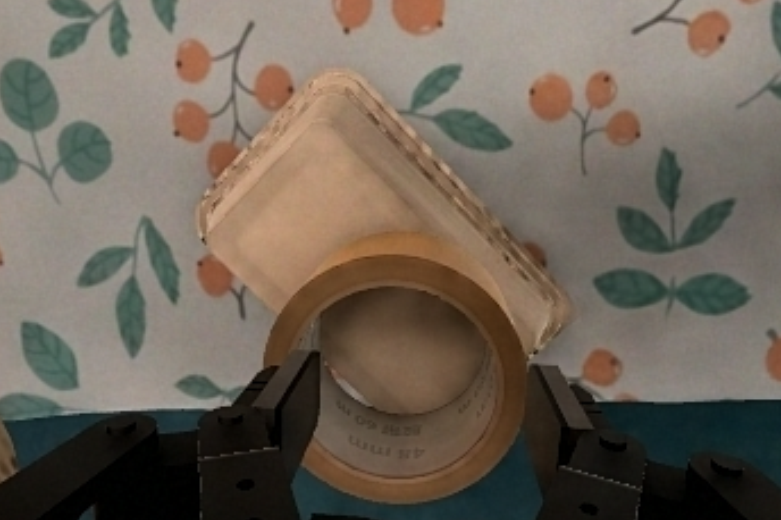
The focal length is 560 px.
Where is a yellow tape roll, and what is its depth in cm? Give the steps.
Pixel: (441, 453)
Edge pixels: (347, 243), (449, 494)
Apparent size = sqrt((449 - 347)**2 + (494 - 243)**2) = 271 px
True size ~ 10.4 cm
Depth = focal length * true size / apparent size = 560 * 10.4 / 271 = 21.5 cm
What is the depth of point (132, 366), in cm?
32.2
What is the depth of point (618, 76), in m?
0.275
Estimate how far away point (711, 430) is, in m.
0.315
